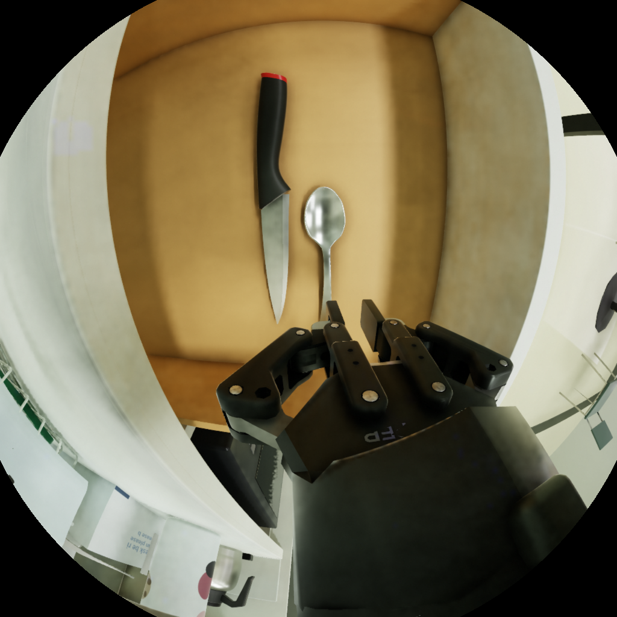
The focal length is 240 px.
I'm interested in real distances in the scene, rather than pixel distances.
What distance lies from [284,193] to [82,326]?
0.564ft

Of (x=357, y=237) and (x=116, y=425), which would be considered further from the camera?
(x=357, y=237)

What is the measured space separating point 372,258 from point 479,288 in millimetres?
103

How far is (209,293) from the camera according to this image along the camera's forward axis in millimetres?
239

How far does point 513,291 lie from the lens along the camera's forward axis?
111 mm

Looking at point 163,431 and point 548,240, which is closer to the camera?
point 548,240

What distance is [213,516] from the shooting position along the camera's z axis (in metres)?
0.160

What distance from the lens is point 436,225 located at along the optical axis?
19.7 cm

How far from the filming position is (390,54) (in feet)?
0.398

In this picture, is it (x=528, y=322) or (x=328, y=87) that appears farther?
(x=328, y=87)

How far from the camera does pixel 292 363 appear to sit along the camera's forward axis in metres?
0.120

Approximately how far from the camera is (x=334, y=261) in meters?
0.219

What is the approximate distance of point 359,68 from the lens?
134 millimetres

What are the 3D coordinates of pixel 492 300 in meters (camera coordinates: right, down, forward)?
(0.131, -0.006, 0.133)

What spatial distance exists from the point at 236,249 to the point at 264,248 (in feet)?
0.101

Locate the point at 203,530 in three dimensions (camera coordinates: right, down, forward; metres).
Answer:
(-0.147, 0.311, 0.203)

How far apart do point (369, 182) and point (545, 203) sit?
146 mm
